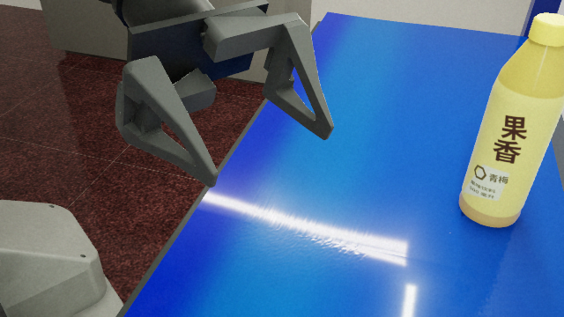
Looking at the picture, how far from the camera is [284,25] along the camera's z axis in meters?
0.341

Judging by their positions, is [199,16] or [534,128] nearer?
[199,16]

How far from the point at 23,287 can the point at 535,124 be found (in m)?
0.874

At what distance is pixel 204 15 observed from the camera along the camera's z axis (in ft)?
1.062

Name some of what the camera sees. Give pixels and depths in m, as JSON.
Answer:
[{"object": "yellow drink bottle", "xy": [487, 191], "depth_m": 0.486}]

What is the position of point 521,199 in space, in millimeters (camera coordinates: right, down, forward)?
(233, 40, 488)

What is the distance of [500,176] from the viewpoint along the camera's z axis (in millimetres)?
471

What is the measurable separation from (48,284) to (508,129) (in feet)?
2.759

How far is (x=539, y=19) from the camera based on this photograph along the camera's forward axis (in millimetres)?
407

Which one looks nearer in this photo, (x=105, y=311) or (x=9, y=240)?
(x=9, y=240)

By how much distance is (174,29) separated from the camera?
0.314 meters

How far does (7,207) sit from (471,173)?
89.5 cm

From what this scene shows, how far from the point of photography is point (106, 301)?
1033 millimetres

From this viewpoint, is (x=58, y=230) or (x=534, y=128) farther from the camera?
(x=58, y=230)

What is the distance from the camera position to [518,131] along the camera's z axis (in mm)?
440

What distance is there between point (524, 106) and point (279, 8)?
1.696 m

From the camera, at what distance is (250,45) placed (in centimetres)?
33.8

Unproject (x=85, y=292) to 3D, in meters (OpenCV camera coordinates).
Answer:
(-0.391, 0.267, 0.994)
